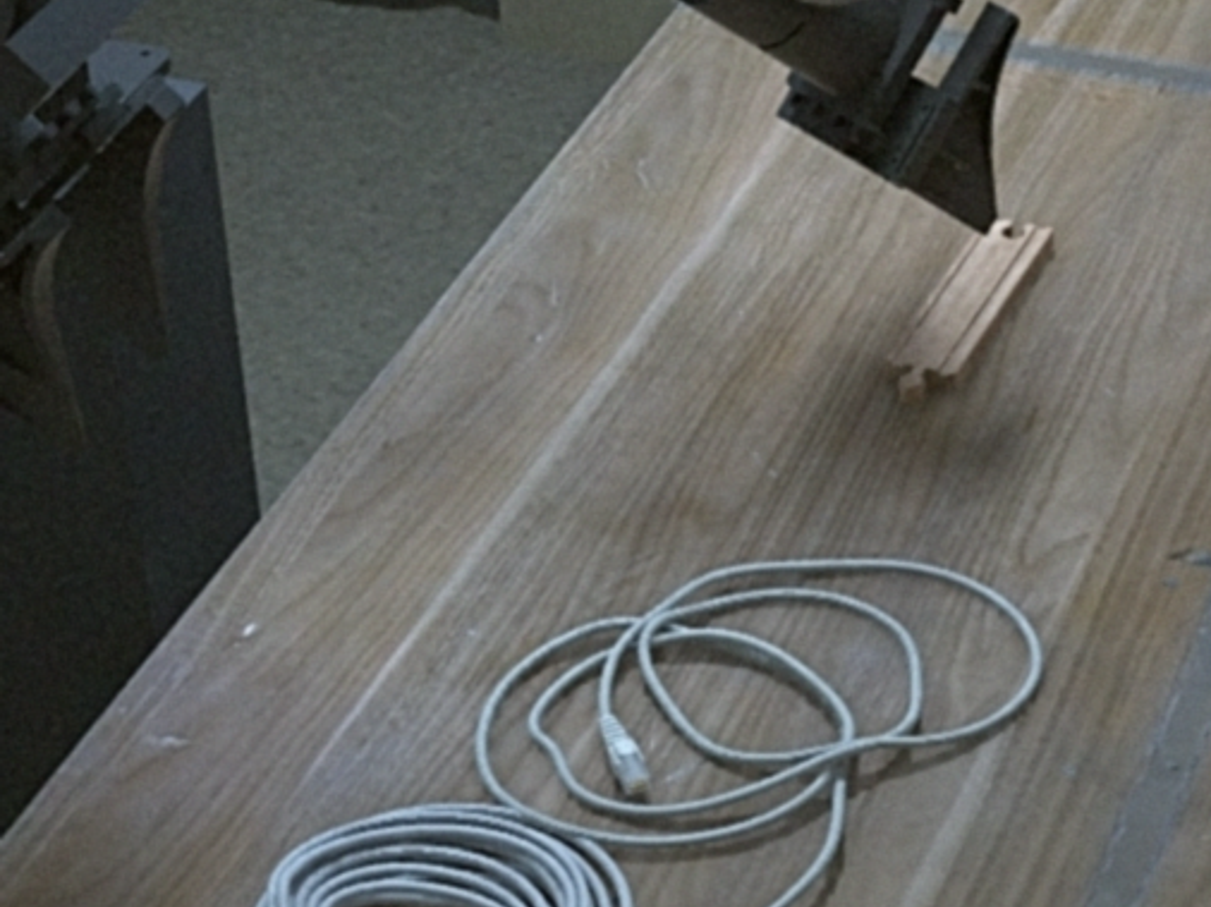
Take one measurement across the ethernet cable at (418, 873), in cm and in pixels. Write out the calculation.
Physical size ≈ 13.8 cm
Edge pixels: (272, 873), (592, 873)
Size in the image = 592 - 272 = 320 px
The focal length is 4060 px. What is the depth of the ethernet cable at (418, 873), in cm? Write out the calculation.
Distance = focal length · physical size / size in the image = 4060 · 13.8 / 320 = 175.1 cm
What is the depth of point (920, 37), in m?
1.97
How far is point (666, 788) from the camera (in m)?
1.80
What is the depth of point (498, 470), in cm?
201.5
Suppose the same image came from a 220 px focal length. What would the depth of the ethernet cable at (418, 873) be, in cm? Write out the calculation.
Distance = focal length · physical size / size in the image = 220 · 13.8 / 320 = 9.5 cm
